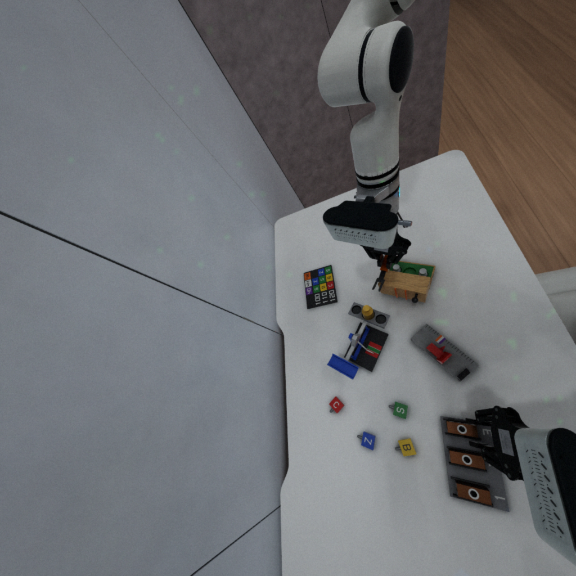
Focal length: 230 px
Edge to edge, the chart seen at [320, 296] spans 8.9 cm.
The distance between the lens and the block seen at [464, 493] is 38.7 cm.
